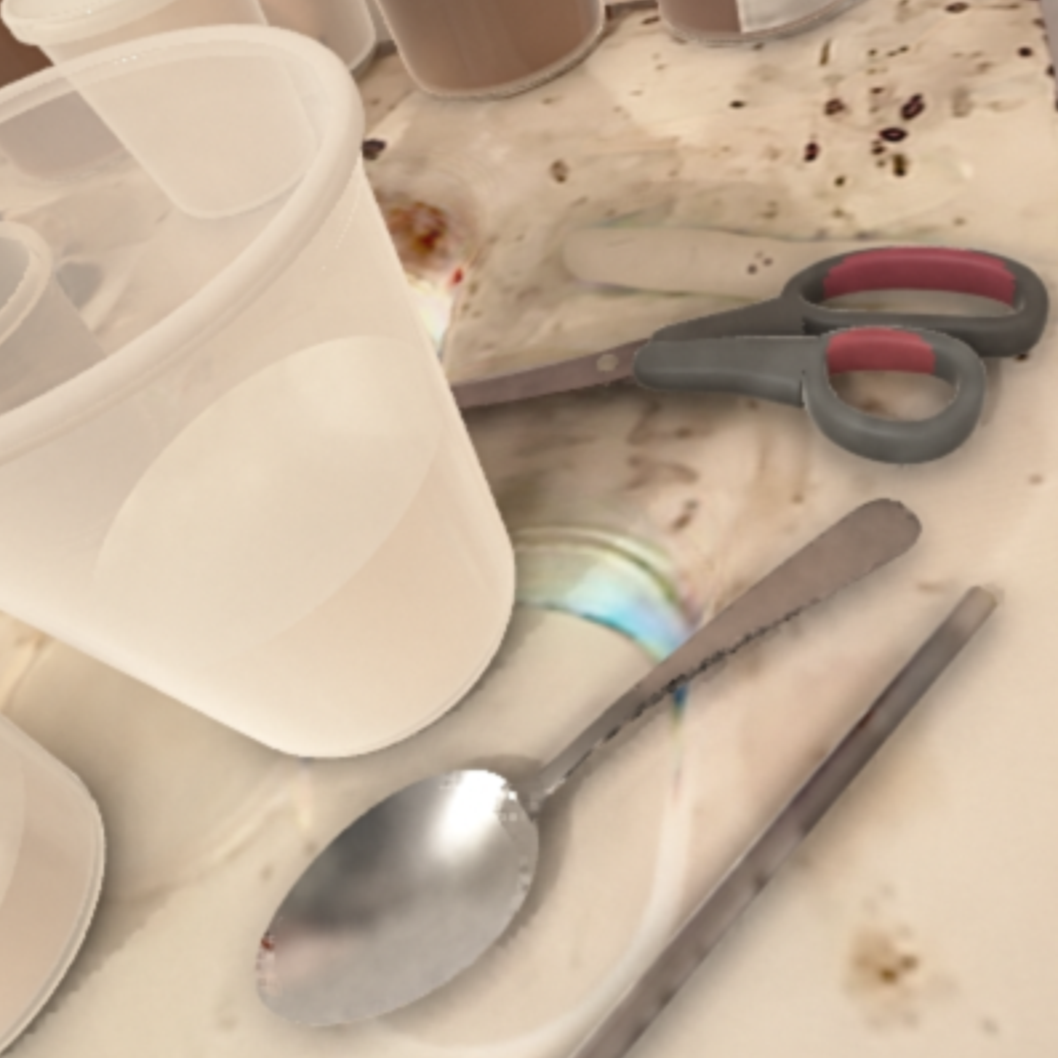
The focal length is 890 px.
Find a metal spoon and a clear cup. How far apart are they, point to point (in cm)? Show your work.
Metal spoon: pixel (369, 952), depth: about 18.1 cm
Clear cup: pixel (113, 254), depth: about 19.7 cm
Gap in the image plane: about 15.8 cm
Depth gap = 19.7 - 18.1 = 1.6 cm
Total distance = sqrt(gap in the image plane^2 + depth gap^2) = sqrt(15.8^2 + 1.6^2) = 15.9 cm
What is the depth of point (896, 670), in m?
0.197
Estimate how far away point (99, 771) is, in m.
0.229
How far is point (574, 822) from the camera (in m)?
0.193
